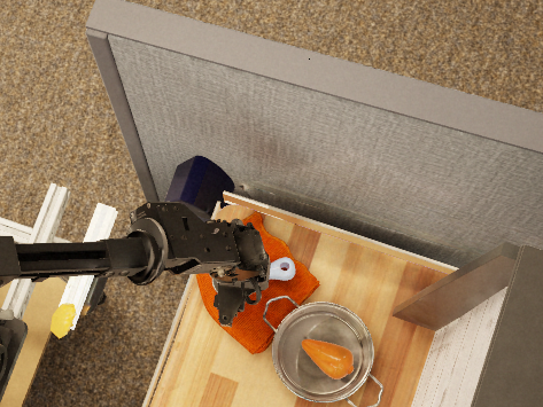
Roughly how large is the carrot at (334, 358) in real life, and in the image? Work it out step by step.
Real size ≈ 4.5 cm
Edge pixels: (316, 340), (349, 373)
Size in pixels = √((349 - 316)² + (373 - 340)²) = 47 px
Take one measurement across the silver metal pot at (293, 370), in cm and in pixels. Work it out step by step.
Real size ≈ 9.8 cm
Edge pixels: (273, 364), (371, 341)
Size in pixels = √((371 - 273)² + (364 - 341)²) = 101 px
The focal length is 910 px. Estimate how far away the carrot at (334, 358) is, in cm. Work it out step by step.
Depth = focal length · real size / size in pixels = 910 · 4.5 / 47 = 87.1 cm
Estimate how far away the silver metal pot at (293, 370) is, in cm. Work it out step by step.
Depth = focal length · real size / size in pixels = 910 · 9.8 / 101 = 88.3 cm
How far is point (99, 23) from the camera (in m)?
0.74
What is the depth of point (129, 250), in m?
0.67
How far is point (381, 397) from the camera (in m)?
0.90
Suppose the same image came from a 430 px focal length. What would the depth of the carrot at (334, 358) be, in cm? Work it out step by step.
Depth = focal length · real size / size in pixels = 430 · 4.5 / 47 = 41.2 cm
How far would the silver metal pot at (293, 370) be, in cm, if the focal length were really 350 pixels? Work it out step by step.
Depth = focal length · real size / size in pixels = 350 · 9.8 / 101 = 34.0 cm
